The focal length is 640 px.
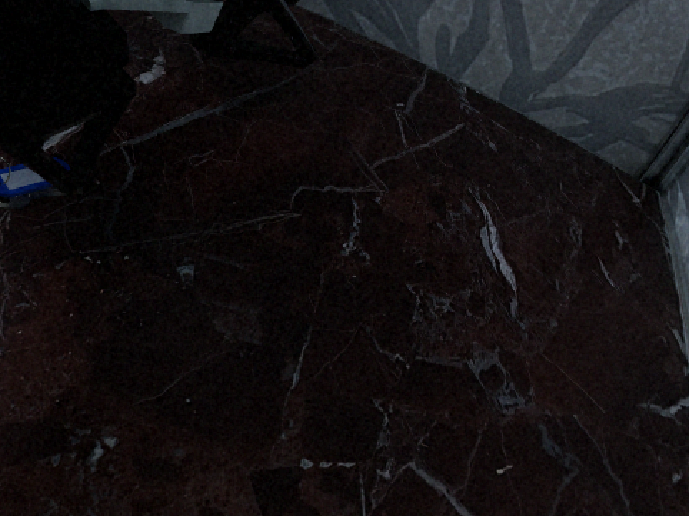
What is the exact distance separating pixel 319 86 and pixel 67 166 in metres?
0.237

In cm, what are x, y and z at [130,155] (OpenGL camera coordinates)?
(-13.2, 6.3, -37.4)

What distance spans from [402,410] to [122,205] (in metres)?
0.192

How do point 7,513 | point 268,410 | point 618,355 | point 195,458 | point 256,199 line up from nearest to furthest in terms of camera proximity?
point 7,513, point 195,458, point 268,410, point 256,199, point 618,355

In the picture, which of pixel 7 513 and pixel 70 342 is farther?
pixel 70 342

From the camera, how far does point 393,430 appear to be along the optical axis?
0.320 meters

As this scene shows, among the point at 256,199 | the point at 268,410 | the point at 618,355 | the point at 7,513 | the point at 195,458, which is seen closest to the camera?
the point at 7,513

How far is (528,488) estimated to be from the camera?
1.069 ft

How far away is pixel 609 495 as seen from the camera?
1.120ft

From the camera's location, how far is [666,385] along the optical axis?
0.425 meters

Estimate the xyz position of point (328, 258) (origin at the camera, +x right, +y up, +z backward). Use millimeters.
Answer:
(-10, 0, -382)

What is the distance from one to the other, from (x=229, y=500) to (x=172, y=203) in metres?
0.179

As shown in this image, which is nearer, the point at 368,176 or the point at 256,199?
the point at 256,199

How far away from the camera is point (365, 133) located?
48.7 cm

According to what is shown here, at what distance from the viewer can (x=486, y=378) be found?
1.205 ft

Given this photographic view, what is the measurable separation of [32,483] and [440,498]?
189 mm

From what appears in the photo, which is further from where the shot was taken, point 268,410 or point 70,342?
point 268,410

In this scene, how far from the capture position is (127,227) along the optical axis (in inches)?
13.23

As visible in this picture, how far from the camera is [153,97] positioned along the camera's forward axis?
41.9cm

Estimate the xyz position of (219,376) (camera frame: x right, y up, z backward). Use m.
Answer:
(-0.058, -0.058, -0.301)

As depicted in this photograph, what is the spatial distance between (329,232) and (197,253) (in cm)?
9.0

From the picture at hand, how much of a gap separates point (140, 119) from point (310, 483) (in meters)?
0.258

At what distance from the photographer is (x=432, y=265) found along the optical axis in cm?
41.5
